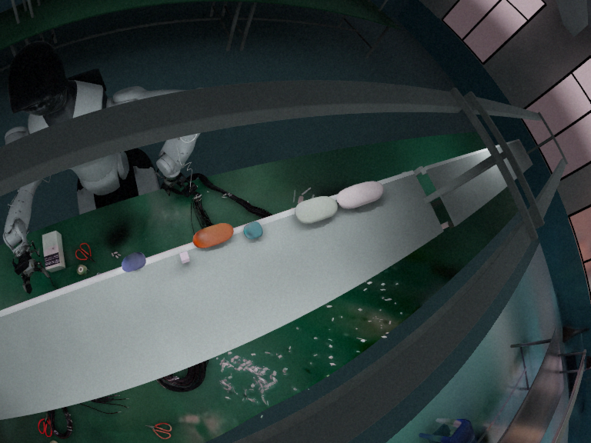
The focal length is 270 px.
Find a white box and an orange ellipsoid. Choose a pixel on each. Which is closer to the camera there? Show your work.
White box: at (51, 244), depth ≈ 85.7 cm
Orange ellipsoid: at (210, 237), depth ≈ 73.2 cm
Depths: 73.2 < 85.7
Closer: orange ellipsoid
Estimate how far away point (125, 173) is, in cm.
115.2
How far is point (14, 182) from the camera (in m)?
0.268
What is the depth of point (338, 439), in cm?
30.1
